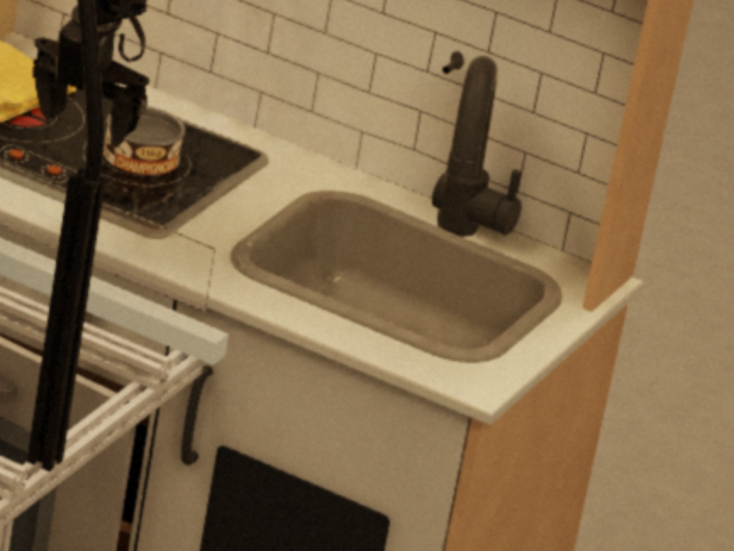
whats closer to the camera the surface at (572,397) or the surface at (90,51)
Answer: the surface at (90,51)
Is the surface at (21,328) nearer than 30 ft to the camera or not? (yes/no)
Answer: yes
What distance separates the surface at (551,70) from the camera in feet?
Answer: 12.1 ft
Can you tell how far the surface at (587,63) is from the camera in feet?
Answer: 12.0 ft
